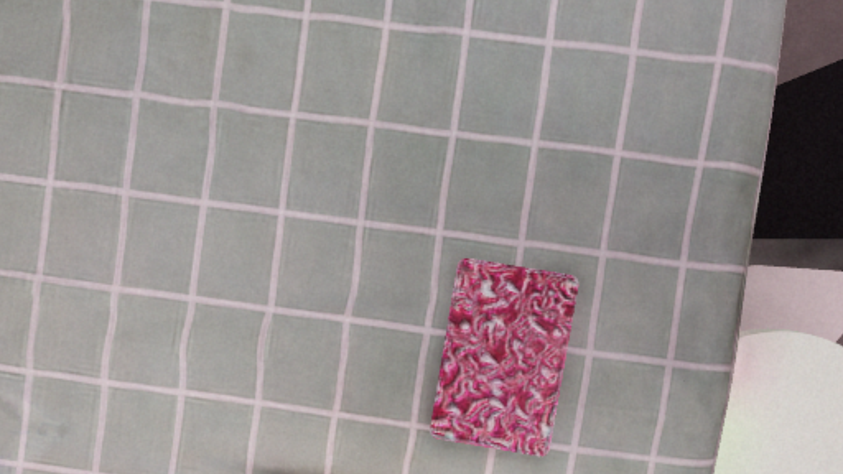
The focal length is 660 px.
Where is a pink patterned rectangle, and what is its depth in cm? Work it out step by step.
Position in the image: (512, 325)
Edges: (488, 447), (519, 266)
Span in pixels = sqrt((519 - 488)**2 + (447 - 266)**2) = 184 px
Physical span ~ 8.6 cm
Depth = focal length * physical span / span in pixels = 660 * 8.6 / 184 = 30.8 cm
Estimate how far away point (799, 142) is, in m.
0.53
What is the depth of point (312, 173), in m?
0.32
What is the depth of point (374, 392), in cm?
31.9
